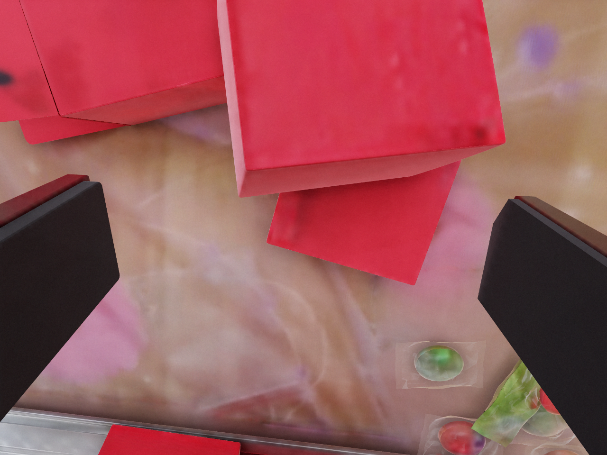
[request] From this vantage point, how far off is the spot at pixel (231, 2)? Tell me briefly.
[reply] I'd estimate 8.4 cm.
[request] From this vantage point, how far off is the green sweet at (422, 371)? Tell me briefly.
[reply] I'd estimate 20.2 cm.
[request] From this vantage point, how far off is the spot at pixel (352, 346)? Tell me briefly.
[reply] I'd estimate 21.5 cm.
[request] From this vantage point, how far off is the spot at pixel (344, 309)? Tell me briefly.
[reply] I'd estimate 21.0 cm.
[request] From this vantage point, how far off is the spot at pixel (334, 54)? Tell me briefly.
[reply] I'd estimate 8.7 cm.
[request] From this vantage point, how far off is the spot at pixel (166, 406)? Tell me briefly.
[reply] I'd estimate 23.0 cm.
